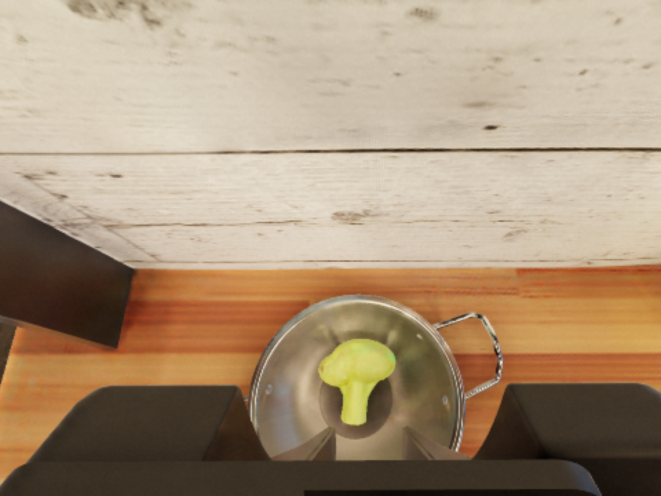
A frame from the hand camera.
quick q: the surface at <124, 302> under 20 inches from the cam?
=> Yes.
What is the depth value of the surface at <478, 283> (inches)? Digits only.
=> 8.5
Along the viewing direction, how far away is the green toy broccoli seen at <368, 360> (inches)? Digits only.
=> 7.2
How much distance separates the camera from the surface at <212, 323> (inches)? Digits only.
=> 8.8
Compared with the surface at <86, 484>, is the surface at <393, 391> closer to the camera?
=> No.
